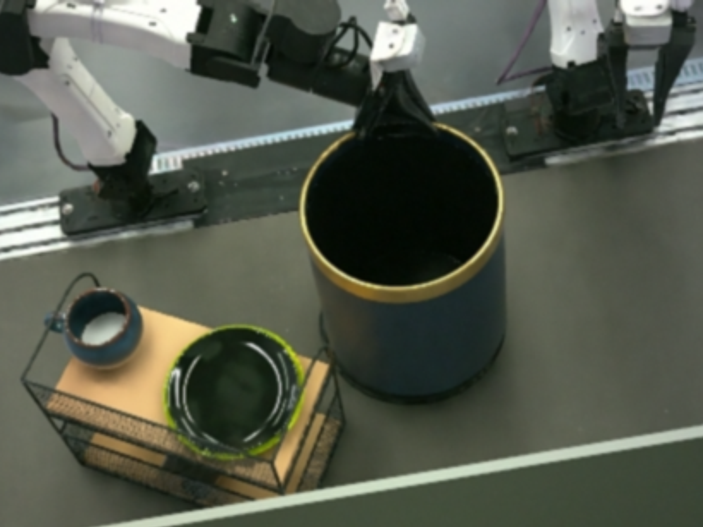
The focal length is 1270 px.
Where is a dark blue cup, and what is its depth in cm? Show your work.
Location: (93, 325)
Edge pixels: (75, 298), (131, 358)
Size in pixels = sqrt((131 - 75)^2 + (358 - 298)^2) = 82 px
True size ≈ 9.3 cm
Depth = focal length * true size / size in pixels = 1270 * 9.3 / 82 = 144.0 cm
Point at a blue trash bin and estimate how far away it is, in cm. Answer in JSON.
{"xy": [362, 318], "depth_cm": 140.3}
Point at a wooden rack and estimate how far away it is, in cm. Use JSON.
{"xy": [138, 383], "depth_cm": 143.2}
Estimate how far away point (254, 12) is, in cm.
136.6
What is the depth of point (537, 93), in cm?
177.8
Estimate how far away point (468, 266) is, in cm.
132.9
